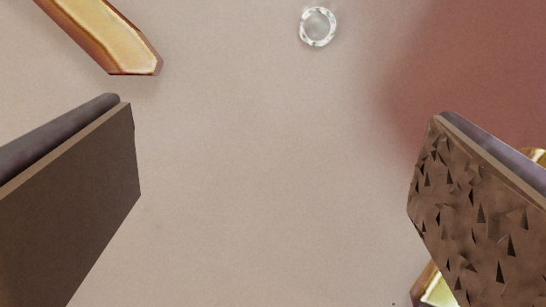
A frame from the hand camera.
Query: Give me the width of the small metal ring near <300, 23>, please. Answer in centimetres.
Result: 2.2 centimetres, roughly.
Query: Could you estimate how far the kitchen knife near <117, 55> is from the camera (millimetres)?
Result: About 211 millimetres from the camera.
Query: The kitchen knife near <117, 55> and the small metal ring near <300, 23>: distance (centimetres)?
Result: About 10.7 centimetres.
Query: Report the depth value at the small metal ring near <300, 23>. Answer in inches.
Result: I'd say 8.5 inches.
